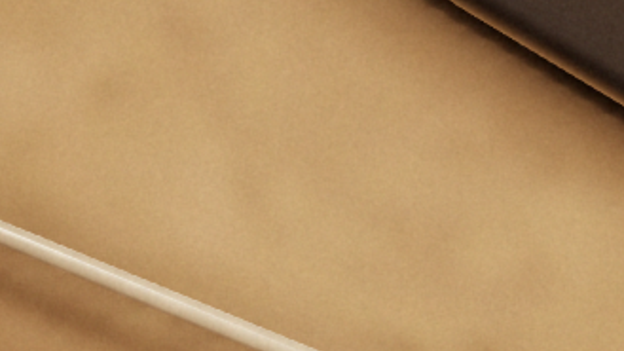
In this picture, how far from the camera is the spot at 516,342? Tell me briefly. Estimated at 25.8 centimeters.
Tell me how far it is between the spot at 516,342 and the spot at 109,29. Tell me briefly. 7.8 centimeters
What distance separates the spot at 183,118 from the camera? Tell me briefly. Looks like 27.8 centimeters.
